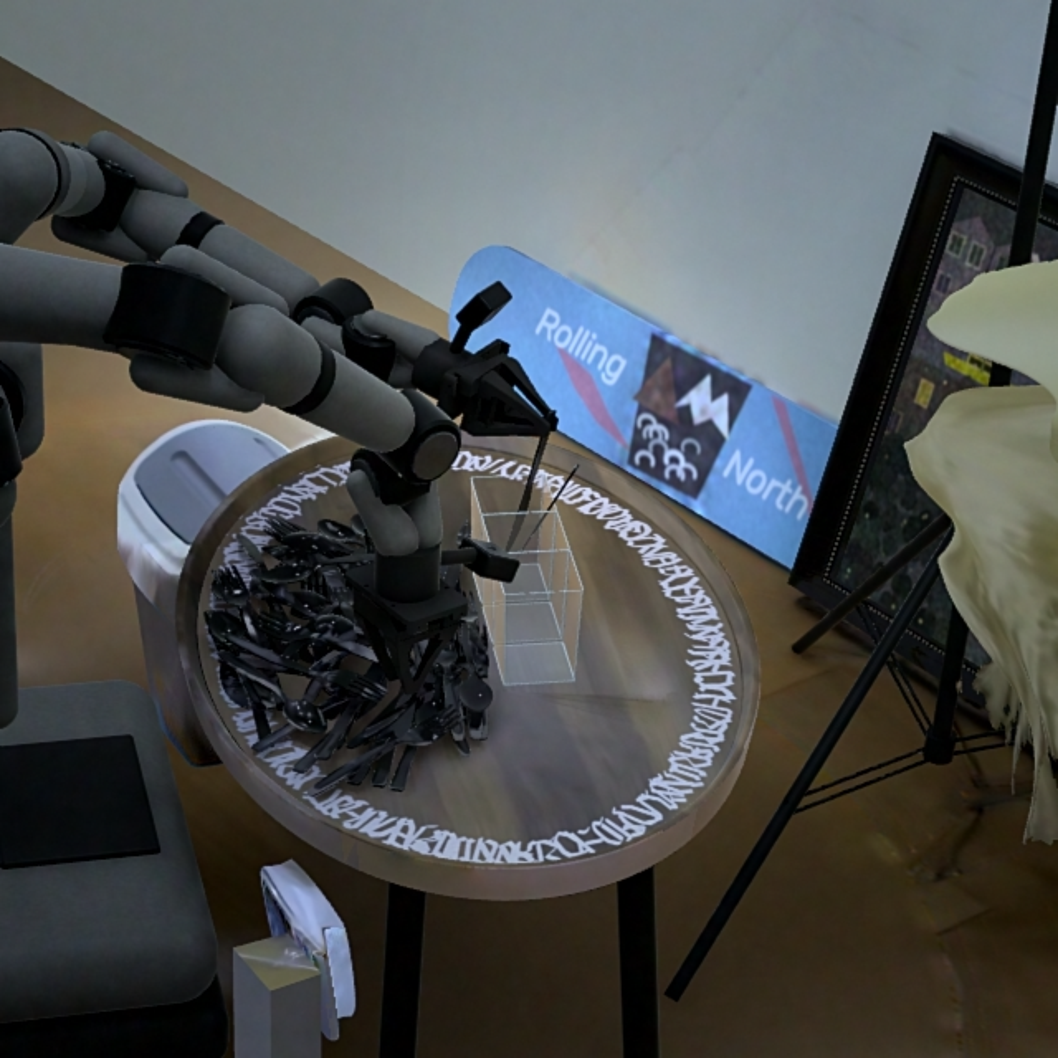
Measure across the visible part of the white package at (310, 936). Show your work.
True span ~ 14.3 cm
Endpoints: (274, 866), (351, 1014)
Apparent span = sqrt((351 - 274)**2 + (1014 - 866)**2) = 167 px
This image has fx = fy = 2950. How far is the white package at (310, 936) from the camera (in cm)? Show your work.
Depth = focal length * true span / apparent span = 2950 * 14.3 / 167 = 252.6 cm
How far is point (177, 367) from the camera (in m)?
2.27
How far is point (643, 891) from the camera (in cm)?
273.2
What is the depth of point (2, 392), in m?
2.48
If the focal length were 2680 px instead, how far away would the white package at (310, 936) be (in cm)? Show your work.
Depth = focal length * true span / apparent span = 2680 * 14.3 / 167 = 229.5 cm
